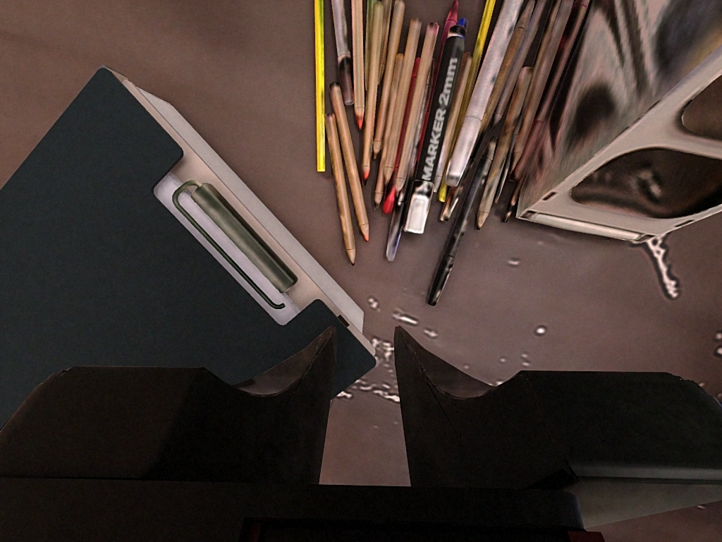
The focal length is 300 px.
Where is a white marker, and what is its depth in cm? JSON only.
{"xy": [465, 142], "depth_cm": 22.3}
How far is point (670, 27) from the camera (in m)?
0.136
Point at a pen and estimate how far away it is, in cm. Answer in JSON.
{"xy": [446, 258], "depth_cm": 25.2}
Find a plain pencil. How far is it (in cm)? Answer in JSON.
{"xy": [399, 113], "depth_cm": 22.5}
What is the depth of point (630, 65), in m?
0.156
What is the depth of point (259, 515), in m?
0.025
